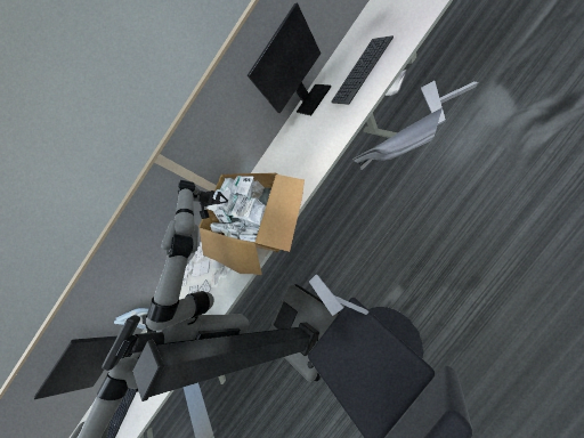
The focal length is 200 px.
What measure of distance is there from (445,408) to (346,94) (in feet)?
4.419

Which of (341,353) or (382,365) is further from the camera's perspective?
(341,353)

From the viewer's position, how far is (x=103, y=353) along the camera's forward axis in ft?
4.396

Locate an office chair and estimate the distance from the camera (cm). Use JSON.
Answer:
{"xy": [388, 353], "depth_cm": 94.5}

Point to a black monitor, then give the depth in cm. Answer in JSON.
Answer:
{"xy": [71, 365], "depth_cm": 125.0}

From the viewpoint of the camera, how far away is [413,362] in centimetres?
88.5

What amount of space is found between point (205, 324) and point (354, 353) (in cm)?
73.3

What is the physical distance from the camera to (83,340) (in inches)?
48.62

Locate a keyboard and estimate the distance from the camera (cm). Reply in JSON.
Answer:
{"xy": [349, 84], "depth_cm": 117.0}

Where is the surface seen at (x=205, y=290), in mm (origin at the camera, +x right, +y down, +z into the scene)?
(-544, 450, 1282)

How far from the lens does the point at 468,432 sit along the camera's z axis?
42.6 centimetres

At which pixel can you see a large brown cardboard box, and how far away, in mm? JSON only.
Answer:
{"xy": [285, 196], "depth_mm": 930}

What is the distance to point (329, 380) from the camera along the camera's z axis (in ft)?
3.420

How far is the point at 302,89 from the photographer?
131.8 centimetres

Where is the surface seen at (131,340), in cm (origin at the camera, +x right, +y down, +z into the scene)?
(-54.4, 41.2, 68.9)

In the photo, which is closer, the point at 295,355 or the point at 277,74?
the point at 277,74

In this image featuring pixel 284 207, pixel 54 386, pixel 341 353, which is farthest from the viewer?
pixel 54 386

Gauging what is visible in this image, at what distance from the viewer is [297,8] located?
3.447ft

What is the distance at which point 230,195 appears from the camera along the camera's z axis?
45.08 inches

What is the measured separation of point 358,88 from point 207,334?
144.3 centimetres

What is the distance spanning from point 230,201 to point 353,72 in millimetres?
1030
